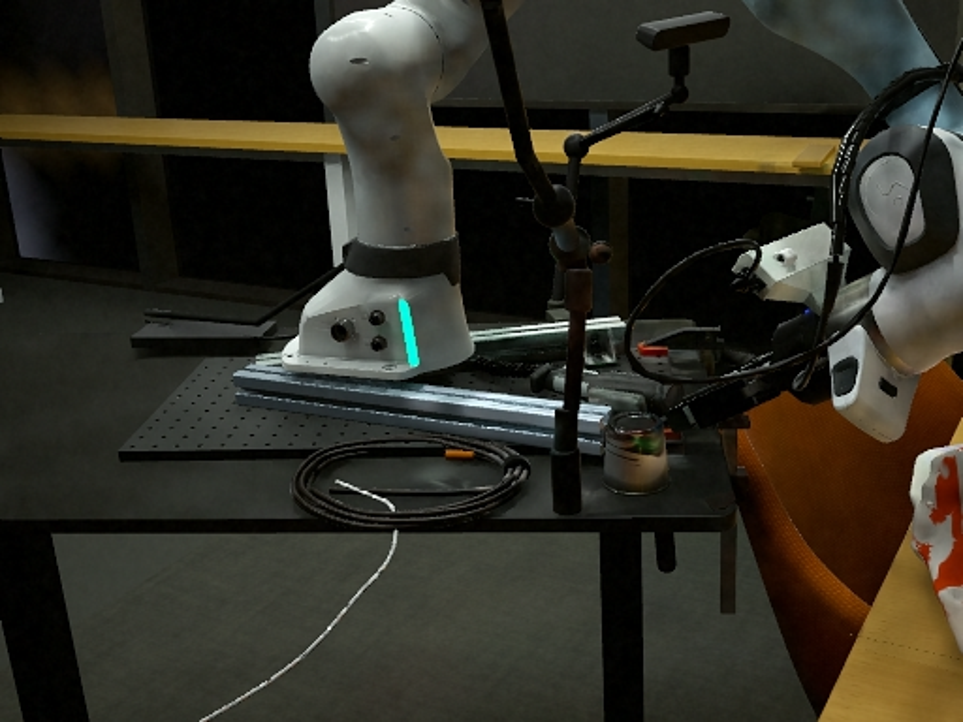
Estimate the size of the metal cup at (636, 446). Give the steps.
Actual size ≈ 8.4 cm
Edges: (636, 412), (636, 495)
Apparent size = 495 − 412 = 83 px
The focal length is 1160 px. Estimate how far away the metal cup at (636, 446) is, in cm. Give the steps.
Distance from the camera = focal length × actual size ÷ apparent size = 1160 × 8.4 ÷ 83 = 117.4 cm
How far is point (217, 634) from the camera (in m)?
2.361
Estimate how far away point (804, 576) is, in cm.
119.1
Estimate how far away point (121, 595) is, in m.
2.531
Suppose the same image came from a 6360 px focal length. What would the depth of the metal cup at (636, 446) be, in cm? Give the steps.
Distance from the camera = focal length × actual size ÷ apparent size = 6360 × 8.4 ÷ 83 = 643.7 cm
